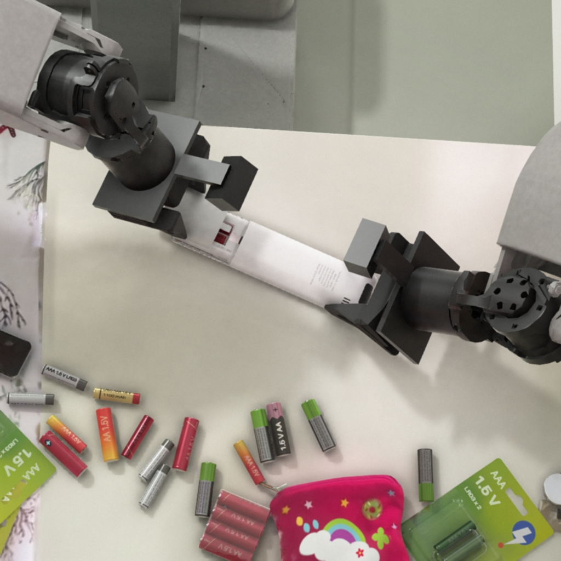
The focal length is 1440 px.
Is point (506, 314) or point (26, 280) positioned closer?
point (506, 314)

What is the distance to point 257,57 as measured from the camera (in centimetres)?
230.8

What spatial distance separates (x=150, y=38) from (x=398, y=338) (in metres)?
0.918

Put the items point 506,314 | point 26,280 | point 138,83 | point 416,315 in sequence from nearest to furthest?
point 506,314
point 416,315
point 26,280
point 138,83

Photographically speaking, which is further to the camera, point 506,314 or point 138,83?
point 138,83

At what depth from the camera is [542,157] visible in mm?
1208

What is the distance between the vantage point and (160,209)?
1.261 m

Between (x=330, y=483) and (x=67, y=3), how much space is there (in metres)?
1.236

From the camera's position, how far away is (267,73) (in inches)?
90.64

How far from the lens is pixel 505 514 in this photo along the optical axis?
52.47 inches

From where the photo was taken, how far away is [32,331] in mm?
1340

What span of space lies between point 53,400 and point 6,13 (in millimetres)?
370

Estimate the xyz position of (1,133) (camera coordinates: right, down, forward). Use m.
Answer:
(-0.268, -0.141, 1.389)

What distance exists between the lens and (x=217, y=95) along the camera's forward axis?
2.285m

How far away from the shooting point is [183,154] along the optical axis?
125.3 centimetres

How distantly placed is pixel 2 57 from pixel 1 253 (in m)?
0.280

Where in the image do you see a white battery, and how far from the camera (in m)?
(153, 462), 1.308 m

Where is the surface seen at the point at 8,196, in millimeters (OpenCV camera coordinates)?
(-259, -80, 1373)

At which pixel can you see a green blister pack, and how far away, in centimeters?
(470,514), 133.0 centimeters
